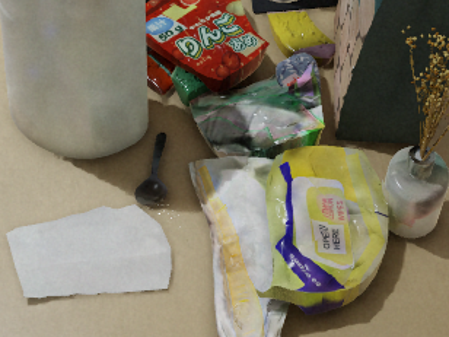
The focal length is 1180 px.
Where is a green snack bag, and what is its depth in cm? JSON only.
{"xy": [279, 118], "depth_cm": 135.7}
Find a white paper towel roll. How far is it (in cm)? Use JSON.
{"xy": [72, 101], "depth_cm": 131.7}
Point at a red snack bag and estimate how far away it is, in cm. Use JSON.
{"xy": [201, 34], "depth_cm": 144.4}
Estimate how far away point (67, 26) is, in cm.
123.0
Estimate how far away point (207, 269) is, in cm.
128.8
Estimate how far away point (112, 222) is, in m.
1.329
